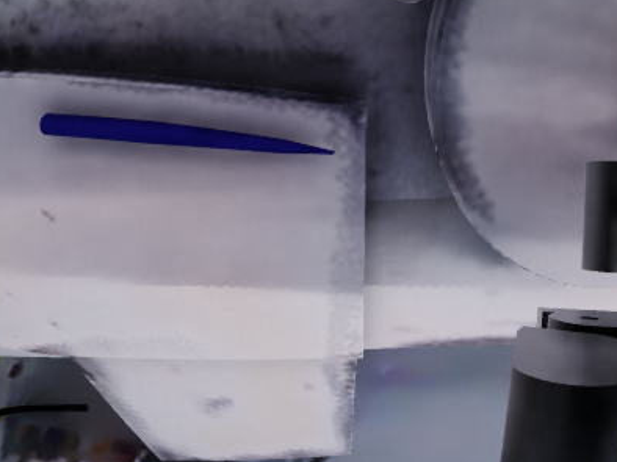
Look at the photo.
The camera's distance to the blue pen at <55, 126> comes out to 13.4 cm.
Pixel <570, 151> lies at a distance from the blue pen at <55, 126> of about 13.9 cm.
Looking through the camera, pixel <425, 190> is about 15.7 cm away.
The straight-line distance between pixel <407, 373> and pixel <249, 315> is 46.0 cm.
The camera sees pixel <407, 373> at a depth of 60.0 cm.
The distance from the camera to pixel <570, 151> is 11.9 cm.
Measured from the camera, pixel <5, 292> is 18.9 cm away.
